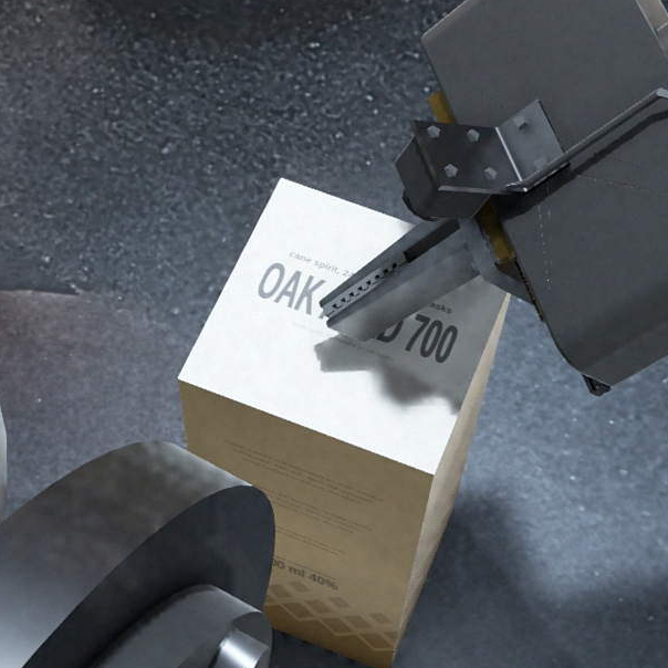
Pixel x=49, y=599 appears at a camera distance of 17 cm.
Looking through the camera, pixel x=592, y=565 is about 77 cm away.
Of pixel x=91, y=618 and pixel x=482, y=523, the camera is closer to pixel x=91, y=618.
